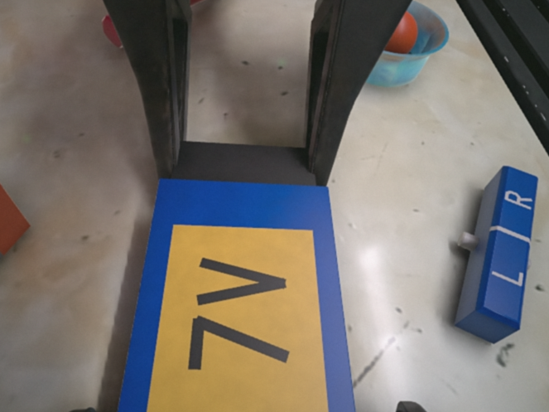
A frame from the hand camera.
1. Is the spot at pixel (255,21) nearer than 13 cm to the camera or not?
No
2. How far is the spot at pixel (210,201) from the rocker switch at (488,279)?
Approximately 8 cm
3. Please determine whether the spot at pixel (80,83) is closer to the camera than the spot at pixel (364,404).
No
